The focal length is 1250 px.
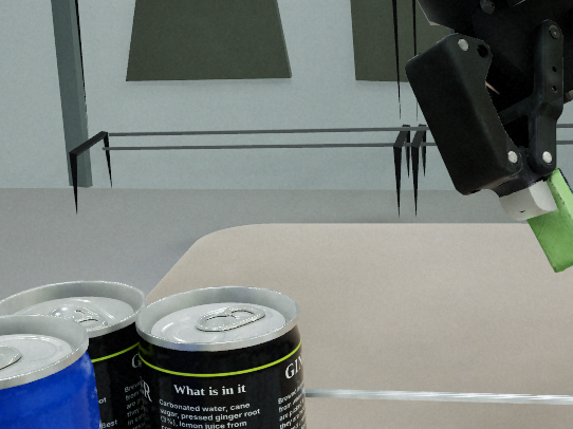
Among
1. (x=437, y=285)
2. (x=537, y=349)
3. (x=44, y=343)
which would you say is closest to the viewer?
(x=44, y=343)

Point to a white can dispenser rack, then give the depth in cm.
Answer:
(444,395), 43.1 cm

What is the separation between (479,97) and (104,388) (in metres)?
0.187

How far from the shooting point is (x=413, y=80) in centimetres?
50.0

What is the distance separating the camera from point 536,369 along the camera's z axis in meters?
0.655

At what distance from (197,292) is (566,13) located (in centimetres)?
21.9

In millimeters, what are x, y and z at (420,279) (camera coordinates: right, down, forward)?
(85, 41, 802)

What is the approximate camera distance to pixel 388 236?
0.896m

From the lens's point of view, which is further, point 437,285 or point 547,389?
point 437,285

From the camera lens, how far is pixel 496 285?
78.2 centimetres

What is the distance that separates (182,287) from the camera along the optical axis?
31.99 inches

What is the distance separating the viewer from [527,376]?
64.6cm

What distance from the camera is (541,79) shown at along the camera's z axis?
0.503m

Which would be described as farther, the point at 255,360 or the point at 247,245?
the point at 247,245

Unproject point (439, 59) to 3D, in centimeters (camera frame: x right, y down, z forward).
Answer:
(5.9, -6.0, 48.7)

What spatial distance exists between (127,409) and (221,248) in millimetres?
490

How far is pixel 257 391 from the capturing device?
14.99 inches

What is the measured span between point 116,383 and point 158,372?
0.79 inches
